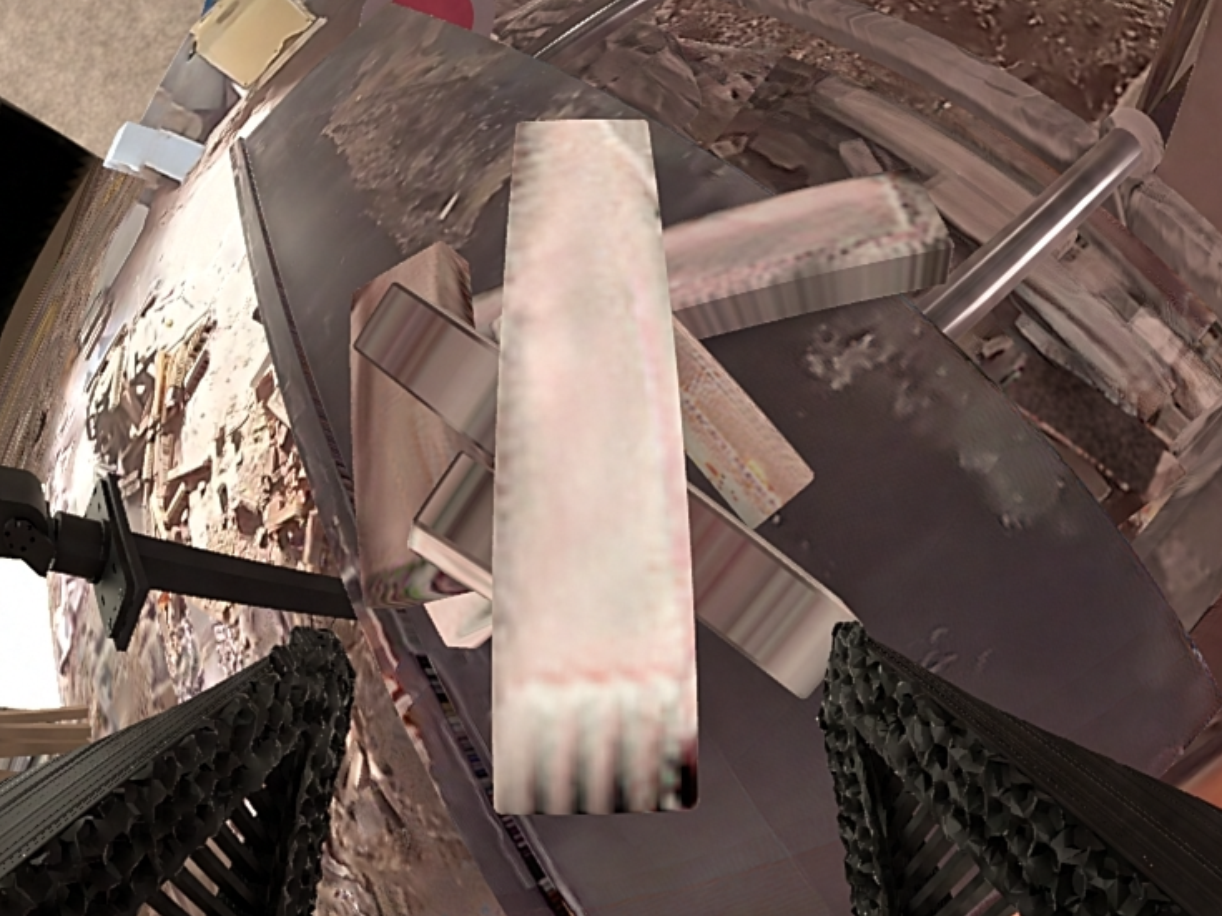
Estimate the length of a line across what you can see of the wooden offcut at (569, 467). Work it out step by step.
Real size ≈ 4.9 cm
Edges: (495, 467), (684, 467)
Size in the image = 684 − 495 = 189 px
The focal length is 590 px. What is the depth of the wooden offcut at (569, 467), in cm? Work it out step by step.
Distance = focal length × real size ÷ size in the image = 590 × 4.9 ÷ 189 = 15.3 cm
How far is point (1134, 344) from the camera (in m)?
0.373
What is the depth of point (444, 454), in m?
0.238
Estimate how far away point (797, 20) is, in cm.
42.1
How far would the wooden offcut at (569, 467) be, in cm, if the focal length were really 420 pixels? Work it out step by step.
Distance = focal length × real size ÷ size in the image = 420 × 4.9 ÷ 189 = 10.9 cm
